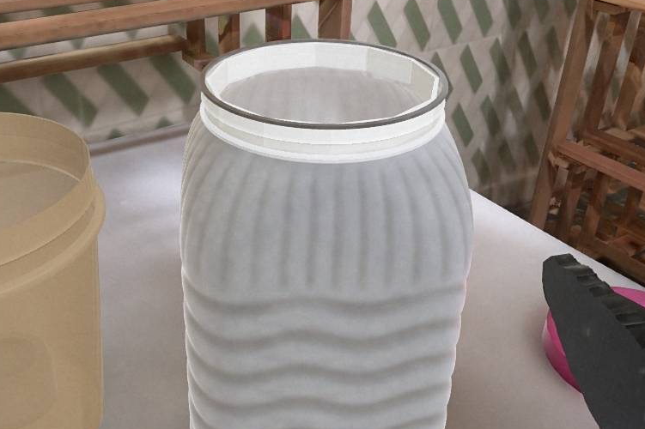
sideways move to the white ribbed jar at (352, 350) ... 3.3 cm to the right
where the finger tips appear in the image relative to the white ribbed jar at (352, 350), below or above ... Above
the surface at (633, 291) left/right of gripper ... Right
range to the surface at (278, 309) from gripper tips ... 9.5 cm
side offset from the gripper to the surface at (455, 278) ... 6.6 cm to the right
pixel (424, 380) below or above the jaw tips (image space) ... Below
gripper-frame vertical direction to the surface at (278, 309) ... Down
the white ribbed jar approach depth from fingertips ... 7.3 cm
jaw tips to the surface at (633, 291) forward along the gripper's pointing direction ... 25.4 cm
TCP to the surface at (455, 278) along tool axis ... 7.6 cm
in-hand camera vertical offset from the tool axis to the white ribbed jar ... 8.0 cm down
